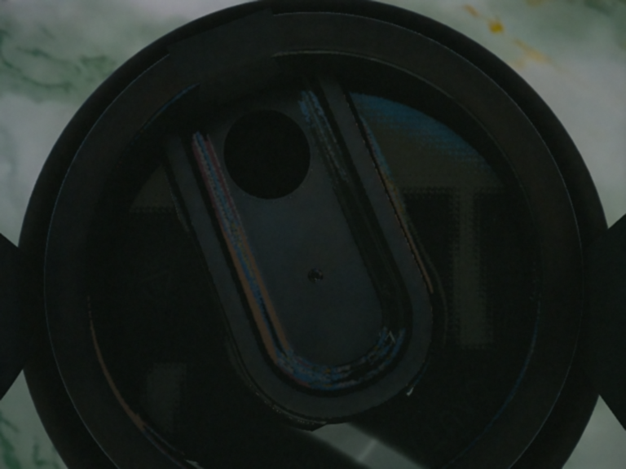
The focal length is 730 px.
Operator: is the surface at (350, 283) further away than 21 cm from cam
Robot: no
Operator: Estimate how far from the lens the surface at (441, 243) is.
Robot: 10 cm
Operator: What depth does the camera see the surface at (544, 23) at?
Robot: 17 cm
